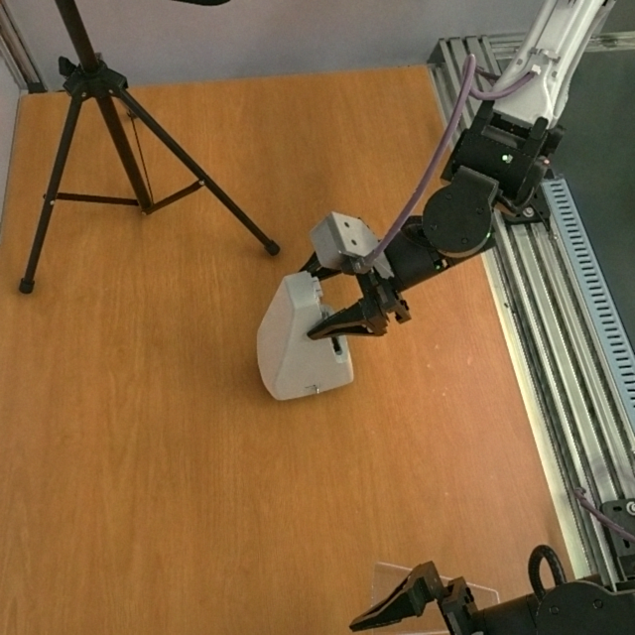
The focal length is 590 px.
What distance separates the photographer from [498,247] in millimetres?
886

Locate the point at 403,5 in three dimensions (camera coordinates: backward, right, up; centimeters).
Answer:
(-100.8, 14.6, 53.3)

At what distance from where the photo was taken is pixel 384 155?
0.952 metres

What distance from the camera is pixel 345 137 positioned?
96.8 cm

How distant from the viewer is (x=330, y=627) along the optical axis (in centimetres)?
64.7

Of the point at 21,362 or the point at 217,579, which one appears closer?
the point at 217,579

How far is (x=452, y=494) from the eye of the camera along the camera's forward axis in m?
0.713

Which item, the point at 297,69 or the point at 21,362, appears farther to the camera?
the point at 297,69

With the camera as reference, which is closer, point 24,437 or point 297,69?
point 24,437

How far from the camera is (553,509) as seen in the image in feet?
2.319

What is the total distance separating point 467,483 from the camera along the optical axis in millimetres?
719

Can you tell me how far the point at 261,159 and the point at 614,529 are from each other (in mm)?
701

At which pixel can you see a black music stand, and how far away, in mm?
(93, 84), 654 mm

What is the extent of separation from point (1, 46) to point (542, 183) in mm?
883

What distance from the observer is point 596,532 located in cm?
69.4

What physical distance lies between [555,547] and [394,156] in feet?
1.997

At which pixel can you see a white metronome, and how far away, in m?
[318, 372], 0.691 m

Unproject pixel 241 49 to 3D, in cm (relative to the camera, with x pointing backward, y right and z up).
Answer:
(-104.0, -13.4, 47.3)

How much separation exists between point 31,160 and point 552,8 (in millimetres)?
781
